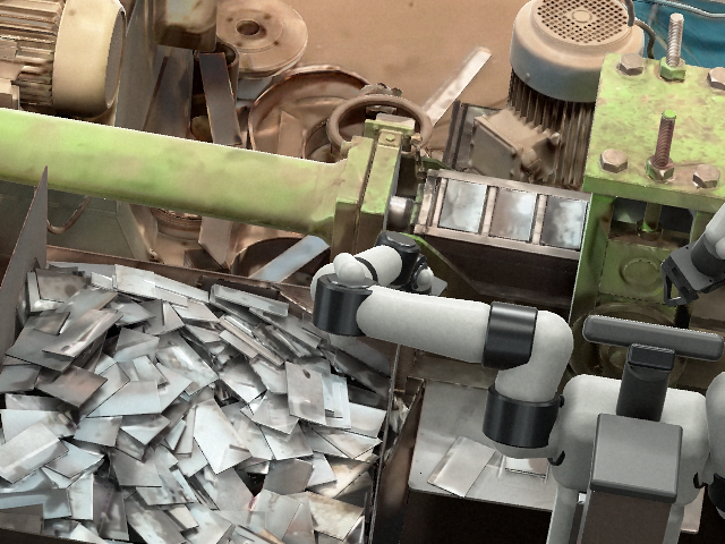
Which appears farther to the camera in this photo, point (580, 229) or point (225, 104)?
point (225, 104)

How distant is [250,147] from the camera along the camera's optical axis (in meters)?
5.831

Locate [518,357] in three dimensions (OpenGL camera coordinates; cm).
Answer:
(20.1, -11.0, -372.5)

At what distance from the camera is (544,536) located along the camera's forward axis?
15.493 ft

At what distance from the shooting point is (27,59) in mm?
4921

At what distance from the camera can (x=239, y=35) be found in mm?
5963

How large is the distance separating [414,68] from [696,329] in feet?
6.281

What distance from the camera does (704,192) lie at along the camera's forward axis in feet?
13.573

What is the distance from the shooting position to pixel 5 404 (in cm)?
413.4

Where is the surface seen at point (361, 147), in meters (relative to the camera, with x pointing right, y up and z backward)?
(-0.001, 0.191, -4.437)

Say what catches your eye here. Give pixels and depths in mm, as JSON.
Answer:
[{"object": "metal strip", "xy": [213, 69], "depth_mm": 5787}, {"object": "metal plate", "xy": [286, 324], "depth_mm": 4340}]

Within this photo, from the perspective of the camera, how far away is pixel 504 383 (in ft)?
12.304

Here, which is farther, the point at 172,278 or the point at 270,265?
the point at 270,265

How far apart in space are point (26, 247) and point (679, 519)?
1.052m

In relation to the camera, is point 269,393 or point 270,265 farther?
point 270,265

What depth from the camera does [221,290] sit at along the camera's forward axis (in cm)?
435.3

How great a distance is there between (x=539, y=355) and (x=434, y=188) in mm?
774

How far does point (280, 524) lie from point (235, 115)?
68.66 inches
